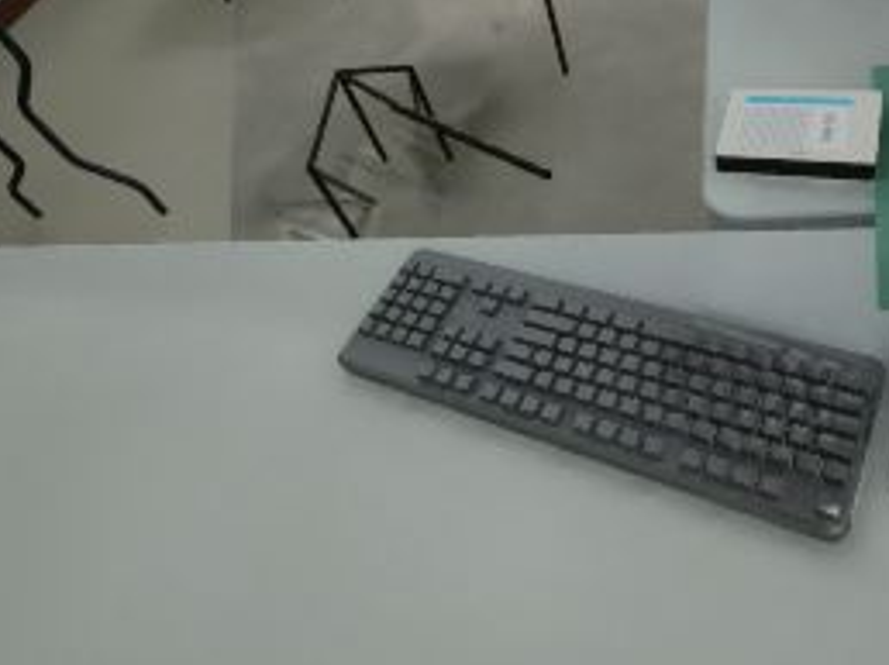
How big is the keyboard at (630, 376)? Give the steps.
Actual span ≈ 43.8 cm
Edge pixels: (382, 294), (868, 455)
Span in pixels = √((868 - 382)² + (455 - 294)²) = 512 px
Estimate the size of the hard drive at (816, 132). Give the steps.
Actual span ≈ 14.5 cm
Edge pixels: (720, 126), (878, 136)
Span in pixels = √((878 - 720)² + (136 - 126)²) = 158 px
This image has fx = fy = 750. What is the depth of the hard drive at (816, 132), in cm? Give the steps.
Depth = focal length × actual span / span in pixels = 750 × 14.5 / 158 = 68.8 cm
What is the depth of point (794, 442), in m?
0.545
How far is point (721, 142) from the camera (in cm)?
74.7
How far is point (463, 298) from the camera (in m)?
0.718
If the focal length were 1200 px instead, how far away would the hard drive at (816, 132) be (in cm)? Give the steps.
Depth = focal length × actual span / span in pixels = 1200 × 14.5 / 158 = 110.1 cm
